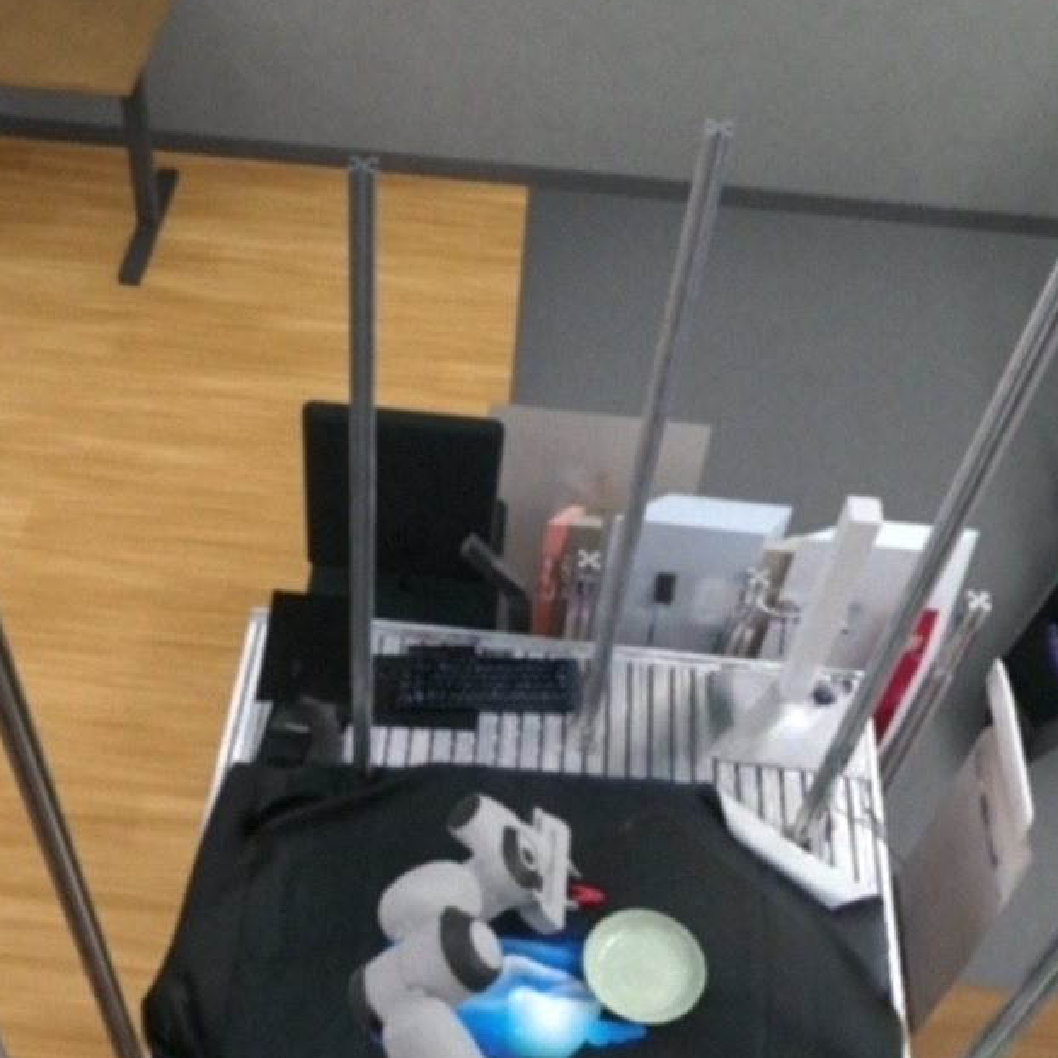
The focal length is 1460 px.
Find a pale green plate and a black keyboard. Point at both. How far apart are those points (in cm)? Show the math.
Pale green plate: pixel (629, 975), depth ≈ 240.1 cm
Black keyboard: pixel (556, 677), depth ≈ 276.1 cm
Offset across the image ≈ 48.8 cm
Depth offset = 276.1 - 240.1 = 36.0 cm
Distance = sqrt(offset across the image^2 + depth offset^2) = sqrt(48.8^2 + 36.0^2) = 60.6 cm
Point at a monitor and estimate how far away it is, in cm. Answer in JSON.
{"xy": [295, 667], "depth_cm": 257.1}
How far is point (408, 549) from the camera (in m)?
3.167
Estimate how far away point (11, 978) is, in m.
3.155
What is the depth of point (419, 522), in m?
3.096
